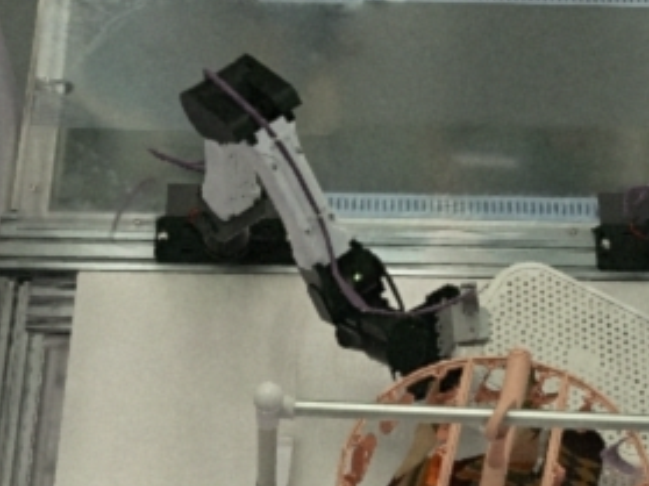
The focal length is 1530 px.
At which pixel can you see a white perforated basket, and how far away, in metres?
(612, 308), 1.978 metres

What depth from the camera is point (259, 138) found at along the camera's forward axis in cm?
172.0

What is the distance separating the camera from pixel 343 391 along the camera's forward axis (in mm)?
2018

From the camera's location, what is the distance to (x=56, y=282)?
2.13 metres

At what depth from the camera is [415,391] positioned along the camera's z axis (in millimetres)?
1902

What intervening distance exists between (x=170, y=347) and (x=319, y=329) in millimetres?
202

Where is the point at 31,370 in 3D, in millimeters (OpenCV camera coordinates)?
(-394, 172, 2052)

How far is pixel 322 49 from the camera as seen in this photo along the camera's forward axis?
2301 millimetres

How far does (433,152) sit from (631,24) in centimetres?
38.5

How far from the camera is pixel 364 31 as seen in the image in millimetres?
2319

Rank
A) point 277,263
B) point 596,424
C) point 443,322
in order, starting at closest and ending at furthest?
1. point 596,424
2. point 443,322
3. point 277,263

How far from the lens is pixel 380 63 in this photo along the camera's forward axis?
2.29 m

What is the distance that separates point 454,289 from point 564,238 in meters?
0.31

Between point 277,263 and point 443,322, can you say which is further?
point 277,263

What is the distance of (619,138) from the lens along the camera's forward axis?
2.22 meters

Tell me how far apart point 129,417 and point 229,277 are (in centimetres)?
24.5

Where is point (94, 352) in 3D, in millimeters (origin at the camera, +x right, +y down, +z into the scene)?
(-308, 147, 2046)

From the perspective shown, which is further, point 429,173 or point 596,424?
point 429,173
